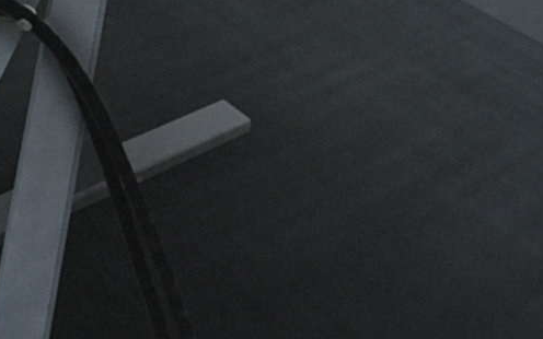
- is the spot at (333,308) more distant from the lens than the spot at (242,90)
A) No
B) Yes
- A) No
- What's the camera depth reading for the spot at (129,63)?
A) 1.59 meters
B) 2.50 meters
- A) 1.59 meters
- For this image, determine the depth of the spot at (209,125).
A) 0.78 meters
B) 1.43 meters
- B) 1.43 meters
